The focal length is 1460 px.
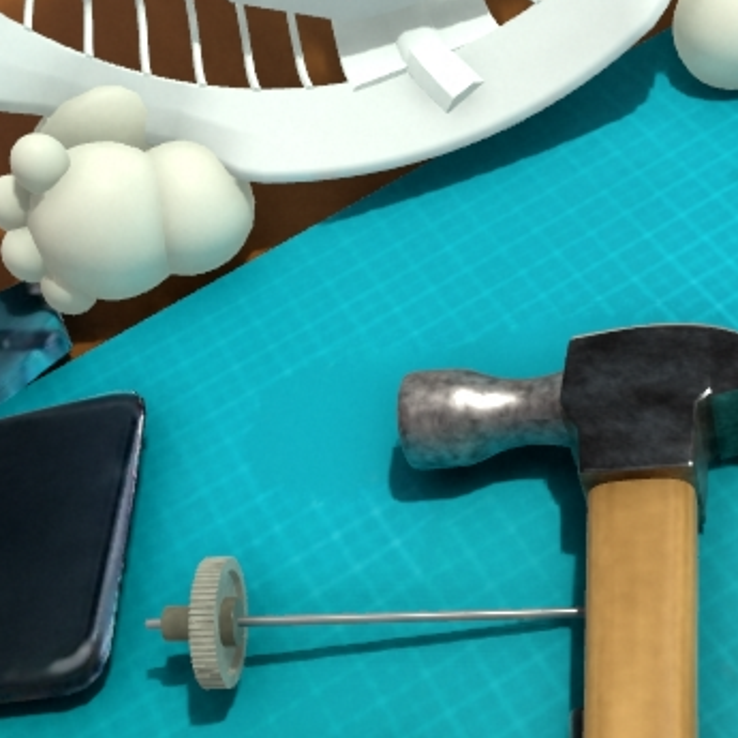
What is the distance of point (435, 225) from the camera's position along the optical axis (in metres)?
0.374

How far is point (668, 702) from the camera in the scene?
0.250m

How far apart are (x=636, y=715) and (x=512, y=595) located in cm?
5.3

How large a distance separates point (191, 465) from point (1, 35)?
11.7 centimetres

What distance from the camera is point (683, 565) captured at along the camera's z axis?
0.269 metres

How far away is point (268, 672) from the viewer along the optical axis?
30.5 cm

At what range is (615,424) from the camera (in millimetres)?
290

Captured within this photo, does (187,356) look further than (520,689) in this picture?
Yes

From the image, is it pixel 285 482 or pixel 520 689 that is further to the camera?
pixel 285 482

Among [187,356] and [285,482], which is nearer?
[285,482]

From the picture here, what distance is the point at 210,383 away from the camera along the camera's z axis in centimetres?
36.2

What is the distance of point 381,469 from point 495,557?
3.8 centimetres

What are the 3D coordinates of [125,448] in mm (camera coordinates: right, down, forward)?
(-55, 18, 342)

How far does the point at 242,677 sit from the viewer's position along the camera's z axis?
306 mm

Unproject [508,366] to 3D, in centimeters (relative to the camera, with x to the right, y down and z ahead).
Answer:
(3.2, -0.1, 33.7)

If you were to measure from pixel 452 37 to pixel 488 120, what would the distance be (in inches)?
1.31

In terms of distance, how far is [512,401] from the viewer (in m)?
0.306

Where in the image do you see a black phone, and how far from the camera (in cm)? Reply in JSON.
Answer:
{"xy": [33, 559], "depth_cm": 33.0}
